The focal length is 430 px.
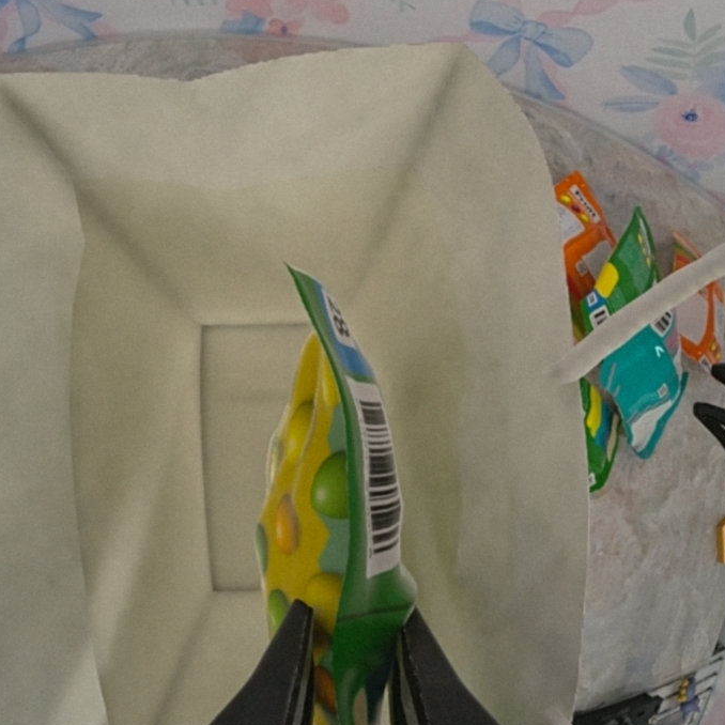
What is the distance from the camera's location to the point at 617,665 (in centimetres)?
35.3

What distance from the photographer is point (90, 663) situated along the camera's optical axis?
0.081m

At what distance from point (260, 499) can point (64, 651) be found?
9.13 inches

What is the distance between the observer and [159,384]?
0.193 meters

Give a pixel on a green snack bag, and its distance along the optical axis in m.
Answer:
(338, 570), 0.076 m

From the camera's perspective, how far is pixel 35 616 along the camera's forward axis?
0.218ft

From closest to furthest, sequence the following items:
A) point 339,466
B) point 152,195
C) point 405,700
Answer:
point 405,700
point 339,466
point 152,195

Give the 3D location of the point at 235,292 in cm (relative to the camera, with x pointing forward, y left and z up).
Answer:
(23.1, 7.0, 4.0)

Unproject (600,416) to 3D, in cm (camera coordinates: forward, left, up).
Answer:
(34.4, -21.6, -4.3)

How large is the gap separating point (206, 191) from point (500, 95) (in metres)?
0.086

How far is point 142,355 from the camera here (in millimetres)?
170

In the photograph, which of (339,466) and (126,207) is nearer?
(339,466)

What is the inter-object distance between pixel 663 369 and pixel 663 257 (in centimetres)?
20.1

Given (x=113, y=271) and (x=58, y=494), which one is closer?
(x=58, y=494)

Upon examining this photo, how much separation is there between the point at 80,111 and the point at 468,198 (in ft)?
0.317

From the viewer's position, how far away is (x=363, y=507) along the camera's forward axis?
6.4cm

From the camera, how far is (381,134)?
102 millimetres

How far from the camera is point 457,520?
4.47 inches
